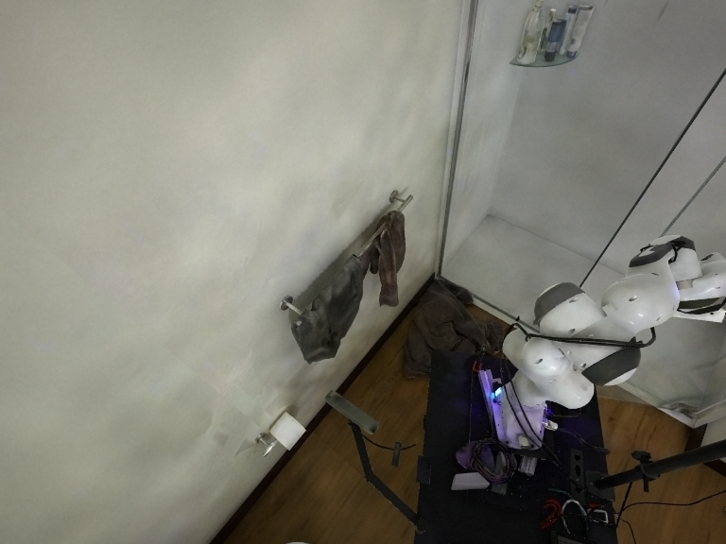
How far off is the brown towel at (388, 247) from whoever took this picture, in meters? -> 1.44
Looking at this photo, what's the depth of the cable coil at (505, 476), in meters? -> 1.20
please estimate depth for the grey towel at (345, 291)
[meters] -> 1.39
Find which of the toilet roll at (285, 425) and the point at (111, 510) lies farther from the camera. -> toilet roll at (285, 425)
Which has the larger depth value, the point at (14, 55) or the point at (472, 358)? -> point at (472, 358)
